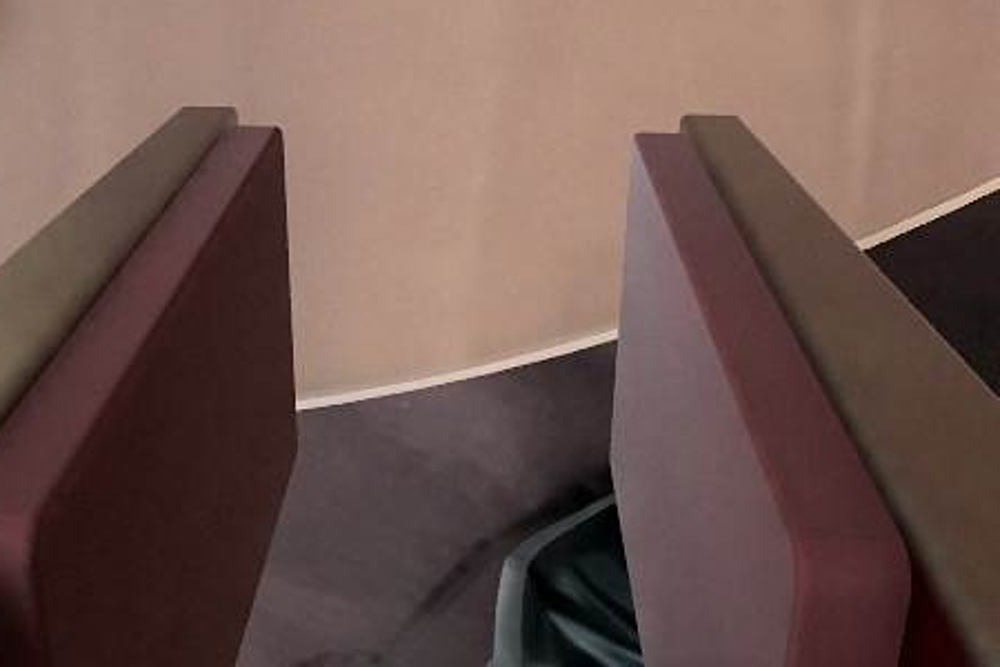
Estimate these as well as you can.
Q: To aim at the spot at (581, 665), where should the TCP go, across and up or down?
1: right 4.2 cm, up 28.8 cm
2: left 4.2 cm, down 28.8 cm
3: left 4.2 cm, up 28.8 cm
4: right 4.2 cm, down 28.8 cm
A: 4
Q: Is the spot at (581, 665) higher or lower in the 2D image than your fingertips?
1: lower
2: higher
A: 1
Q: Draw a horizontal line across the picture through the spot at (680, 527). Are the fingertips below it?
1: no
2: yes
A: 1
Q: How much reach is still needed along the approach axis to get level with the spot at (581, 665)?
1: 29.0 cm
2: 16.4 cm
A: 1
